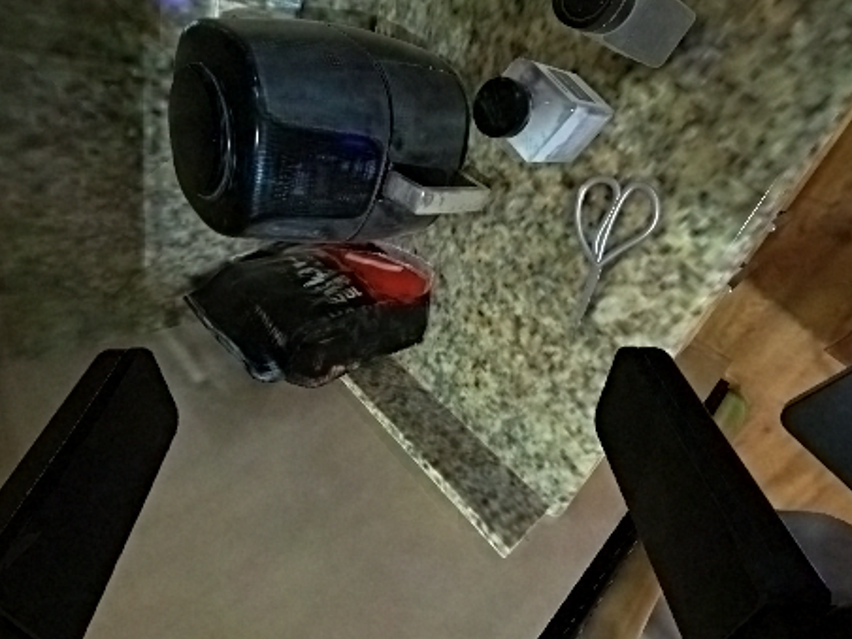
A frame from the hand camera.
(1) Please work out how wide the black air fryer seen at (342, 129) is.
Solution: 36.5 cm.
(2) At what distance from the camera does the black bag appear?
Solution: 66.2 cm.
